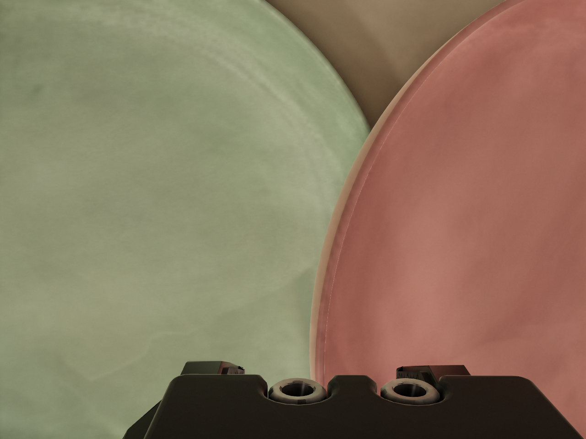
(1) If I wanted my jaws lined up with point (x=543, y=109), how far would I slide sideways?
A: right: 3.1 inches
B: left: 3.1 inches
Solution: A
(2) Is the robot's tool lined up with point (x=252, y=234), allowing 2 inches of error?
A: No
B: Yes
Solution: B
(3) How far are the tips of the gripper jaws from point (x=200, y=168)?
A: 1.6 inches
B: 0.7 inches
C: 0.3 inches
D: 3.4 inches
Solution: D
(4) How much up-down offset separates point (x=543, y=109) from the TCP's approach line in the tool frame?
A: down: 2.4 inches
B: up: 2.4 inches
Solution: B
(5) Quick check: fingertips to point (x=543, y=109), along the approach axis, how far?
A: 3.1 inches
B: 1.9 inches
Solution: A
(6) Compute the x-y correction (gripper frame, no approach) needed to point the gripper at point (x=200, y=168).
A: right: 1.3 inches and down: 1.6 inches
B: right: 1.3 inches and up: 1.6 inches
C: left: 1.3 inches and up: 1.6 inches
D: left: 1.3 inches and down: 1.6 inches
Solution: C
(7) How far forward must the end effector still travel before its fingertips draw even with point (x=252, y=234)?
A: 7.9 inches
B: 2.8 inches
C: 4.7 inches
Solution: B
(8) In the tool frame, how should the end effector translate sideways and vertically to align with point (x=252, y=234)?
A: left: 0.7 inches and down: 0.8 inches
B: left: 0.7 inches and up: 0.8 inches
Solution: B
